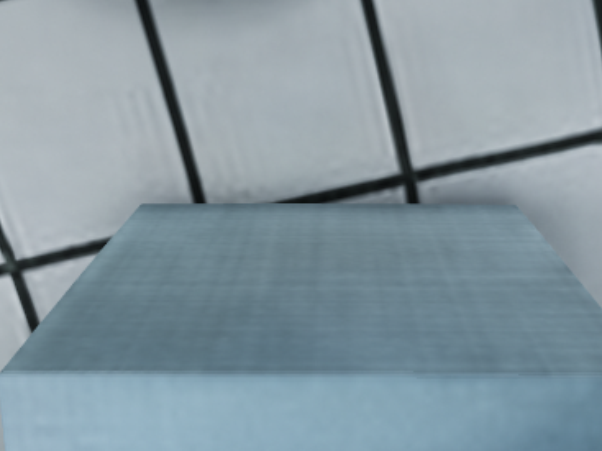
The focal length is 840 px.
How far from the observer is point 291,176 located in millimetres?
154

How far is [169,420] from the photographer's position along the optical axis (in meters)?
0.090

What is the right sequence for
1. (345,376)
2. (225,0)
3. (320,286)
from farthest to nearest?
(225,0) → (320,286) → (345,376)

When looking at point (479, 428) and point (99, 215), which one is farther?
point (99, 215)

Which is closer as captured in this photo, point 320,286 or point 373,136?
point 320,286

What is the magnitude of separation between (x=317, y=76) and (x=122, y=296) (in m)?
0.058

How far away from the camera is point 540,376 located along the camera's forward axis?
87 millimetres

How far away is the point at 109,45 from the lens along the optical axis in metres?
0.148

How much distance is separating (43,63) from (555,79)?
0.091m

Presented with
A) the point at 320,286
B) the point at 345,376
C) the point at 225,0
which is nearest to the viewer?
the point at 345,376

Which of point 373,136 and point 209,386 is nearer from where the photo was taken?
point 209,386

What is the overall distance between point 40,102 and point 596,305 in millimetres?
101

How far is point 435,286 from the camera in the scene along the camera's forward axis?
0.370 ft

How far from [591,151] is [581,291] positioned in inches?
1.88

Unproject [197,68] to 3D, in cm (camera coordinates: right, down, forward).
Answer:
(-1.8, -2.8, 14.9)

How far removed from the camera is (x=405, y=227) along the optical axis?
0.458 ft

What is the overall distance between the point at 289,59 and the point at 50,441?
3.20 inches

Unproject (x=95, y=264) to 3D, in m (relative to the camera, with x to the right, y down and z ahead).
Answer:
(-0.030, 0.006, 0.122)

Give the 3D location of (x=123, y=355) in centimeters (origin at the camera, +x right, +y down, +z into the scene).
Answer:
(-2.0, 1.4, 9.3)

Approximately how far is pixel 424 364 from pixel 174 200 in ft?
0.256

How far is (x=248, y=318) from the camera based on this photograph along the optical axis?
10.2cm

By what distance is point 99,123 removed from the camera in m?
0.152

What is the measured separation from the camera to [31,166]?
0.507 feet
